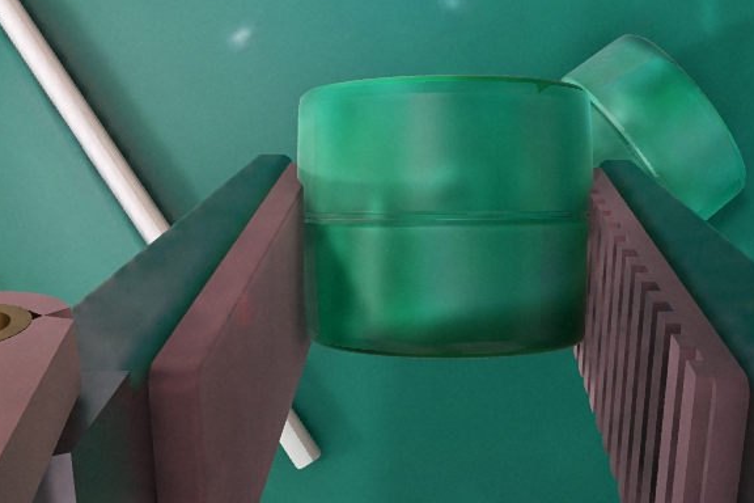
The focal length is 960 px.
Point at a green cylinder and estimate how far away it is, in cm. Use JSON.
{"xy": [388, 178], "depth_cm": 9.1}
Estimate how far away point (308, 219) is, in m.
0.099
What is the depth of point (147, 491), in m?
0.057
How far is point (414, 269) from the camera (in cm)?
9.1
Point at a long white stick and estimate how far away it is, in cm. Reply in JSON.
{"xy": [62, 80], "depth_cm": 16.8}
